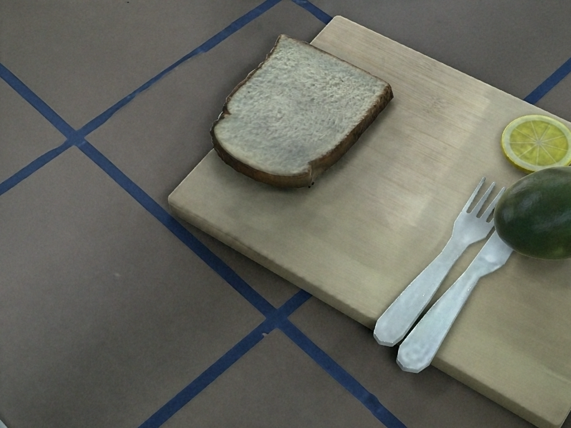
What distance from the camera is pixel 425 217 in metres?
0.776

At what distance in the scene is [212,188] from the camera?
0.797 meters

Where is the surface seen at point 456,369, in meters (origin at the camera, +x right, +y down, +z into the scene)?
(0.117, 0.106, 0.705)

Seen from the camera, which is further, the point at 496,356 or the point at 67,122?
the point at 67,122

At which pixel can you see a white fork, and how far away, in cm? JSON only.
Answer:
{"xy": [401, 317], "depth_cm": 72.1}

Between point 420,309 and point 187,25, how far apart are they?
1.165 ft

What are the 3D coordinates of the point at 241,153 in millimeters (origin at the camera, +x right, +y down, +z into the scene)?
(-34, -47, 797)

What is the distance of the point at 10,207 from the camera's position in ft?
2.671

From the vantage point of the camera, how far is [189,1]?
93.8 cm

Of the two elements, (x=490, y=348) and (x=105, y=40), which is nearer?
(x=490, y=348)

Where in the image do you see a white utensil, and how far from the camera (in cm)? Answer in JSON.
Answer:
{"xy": [418, 357], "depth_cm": 70.3}

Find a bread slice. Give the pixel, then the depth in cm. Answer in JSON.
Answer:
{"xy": [312, 106], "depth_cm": 82.4}

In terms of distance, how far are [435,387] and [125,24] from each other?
1.421 ft

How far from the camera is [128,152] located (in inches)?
33.13

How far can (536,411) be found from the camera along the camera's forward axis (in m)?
0.685

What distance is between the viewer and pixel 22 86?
34.87 inches

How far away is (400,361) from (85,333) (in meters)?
0.228

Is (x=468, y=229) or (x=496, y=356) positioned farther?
(x=468, y=229)

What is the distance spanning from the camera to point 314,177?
31.38 inches

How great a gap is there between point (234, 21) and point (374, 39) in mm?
130
